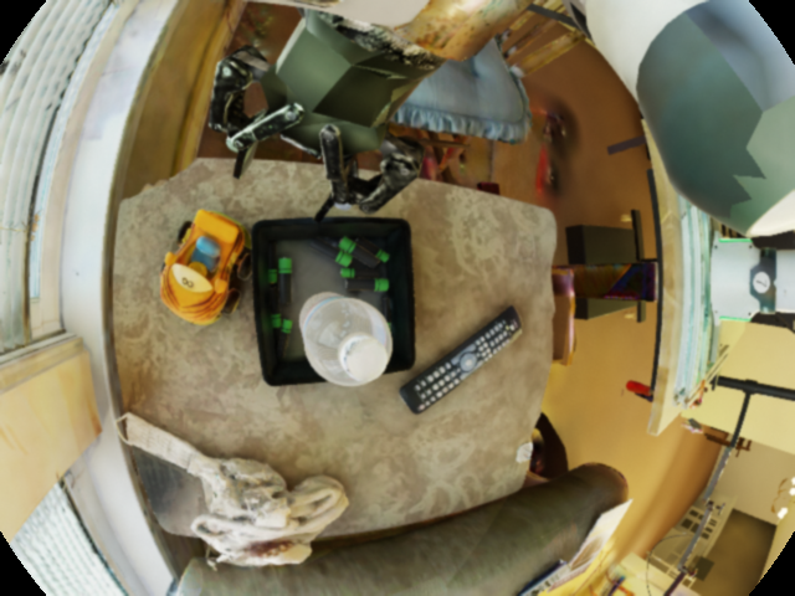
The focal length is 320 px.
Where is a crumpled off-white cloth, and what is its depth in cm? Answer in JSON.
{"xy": [255, 502], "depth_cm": 27.9}
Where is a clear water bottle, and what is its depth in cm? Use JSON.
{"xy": [331, 316], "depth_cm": 20.5}
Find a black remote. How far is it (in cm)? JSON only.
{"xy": [462, 363], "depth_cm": 40.7}
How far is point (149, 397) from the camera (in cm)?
29.5
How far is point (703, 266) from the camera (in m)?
0.391
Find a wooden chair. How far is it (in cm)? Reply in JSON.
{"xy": [565, 41], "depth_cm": 43.7}
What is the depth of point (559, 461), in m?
1.152
